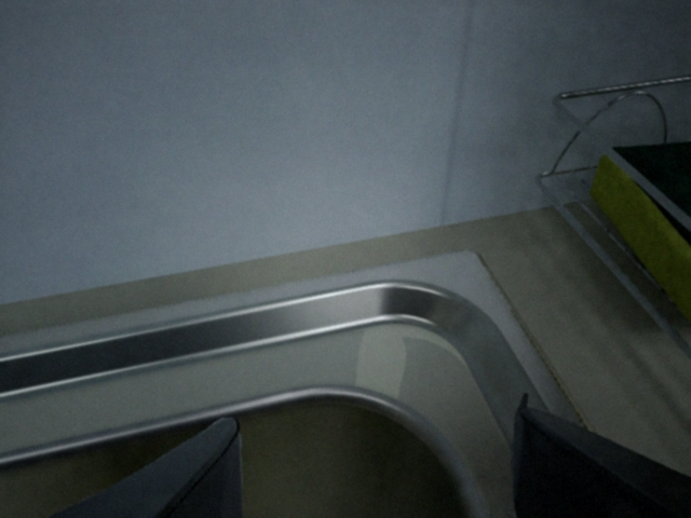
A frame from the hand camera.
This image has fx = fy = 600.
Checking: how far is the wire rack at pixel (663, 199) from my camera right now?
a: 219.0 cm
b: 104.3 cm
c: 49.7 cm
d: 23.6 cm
d
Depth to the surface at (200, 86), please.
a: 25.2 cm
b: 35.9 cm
a
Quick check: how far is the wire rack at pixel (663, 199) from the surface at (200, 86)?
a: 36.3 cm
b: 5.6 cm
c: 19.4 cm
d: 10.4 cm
c
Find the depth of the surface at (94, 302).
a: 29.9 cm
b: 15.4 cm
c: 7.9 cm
a
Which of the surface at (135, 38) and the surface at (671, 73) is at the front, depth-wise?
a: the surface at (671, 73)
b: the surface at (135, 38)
b
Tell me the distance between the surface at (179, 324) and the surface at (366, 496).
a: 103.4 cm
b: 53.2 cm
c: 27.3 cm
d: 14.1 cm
d
